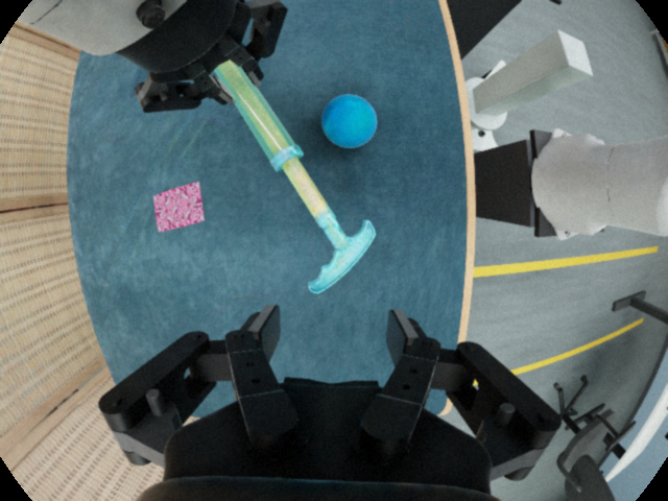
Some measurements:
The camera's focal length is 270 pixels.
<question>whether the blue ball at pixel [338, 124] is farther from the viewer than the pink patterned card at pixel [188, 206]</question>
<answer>No</answer>
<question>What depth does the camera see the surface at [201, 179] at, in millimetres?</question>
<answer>338 millimetres</answer>
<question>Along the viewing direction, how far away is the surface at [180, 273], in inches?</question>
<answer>14.4 inches</answer>
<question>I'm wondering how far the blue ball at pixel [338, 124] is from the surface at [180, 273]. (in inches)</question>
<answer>12.2 inches</answer>
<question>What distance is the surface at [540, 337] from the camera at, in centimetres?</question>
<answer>120.6 centimetres</answer>
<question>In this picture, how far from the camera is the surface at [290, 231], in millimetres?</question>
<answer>352 millimetres</answer>
